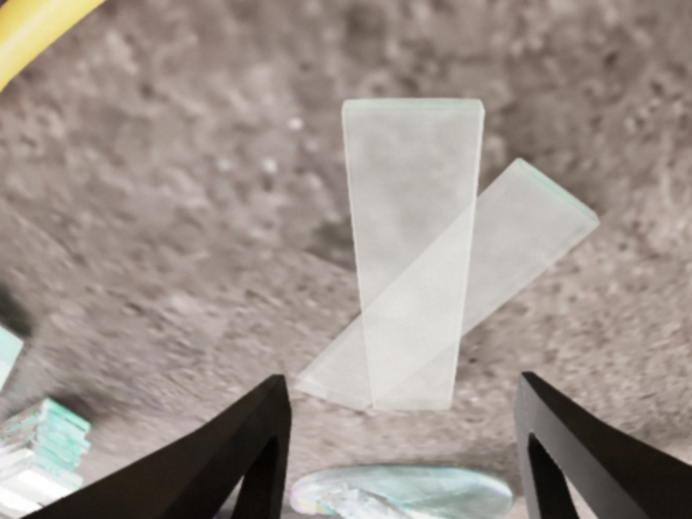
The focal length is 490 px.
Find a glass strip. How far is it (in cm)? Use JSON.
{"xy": [425, 191], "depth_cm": 10.6}
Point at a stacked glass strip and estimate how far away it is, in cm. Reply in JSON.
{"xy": [48, 485], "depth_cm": 19.7}
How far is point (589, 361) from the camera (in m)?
0.17
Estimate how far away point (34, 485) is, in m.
0.20
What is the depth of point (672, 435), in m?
0.23
